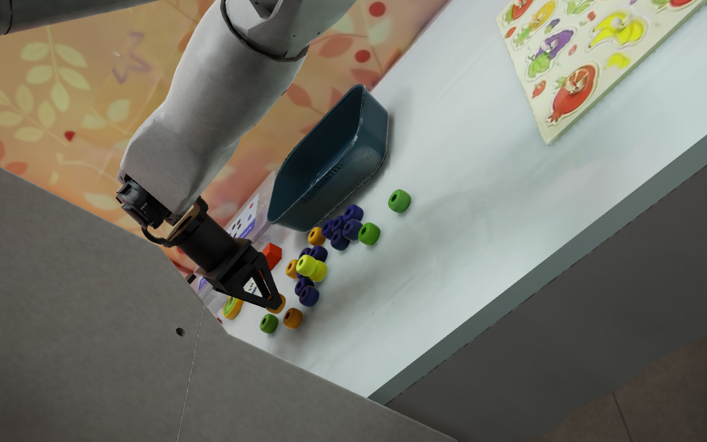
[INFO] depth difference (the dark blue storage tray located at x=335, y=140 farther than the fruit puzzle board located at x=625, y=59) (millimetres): 490
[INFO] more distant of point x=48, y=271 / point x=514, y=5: point x=514, y=5
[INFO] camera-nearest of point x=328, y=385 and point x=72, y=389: point x=72, y=389
